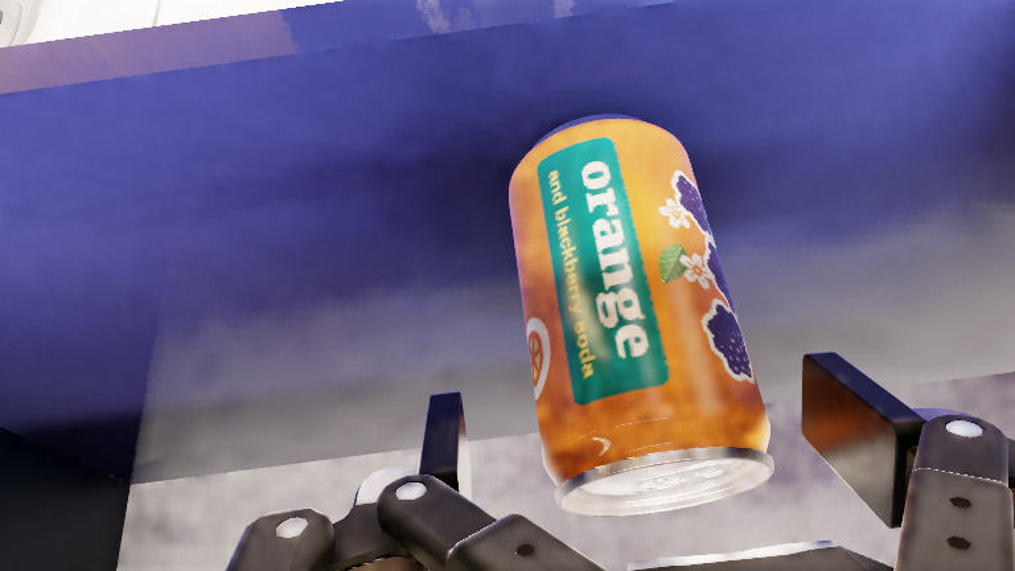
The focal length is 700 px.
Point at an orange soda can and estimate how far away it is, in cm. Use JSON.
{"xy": [682, 419], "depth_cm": 15.3}
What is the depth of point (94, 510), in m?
0.424
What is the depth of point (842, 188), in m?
0.253
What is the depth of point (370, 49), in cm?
17.7
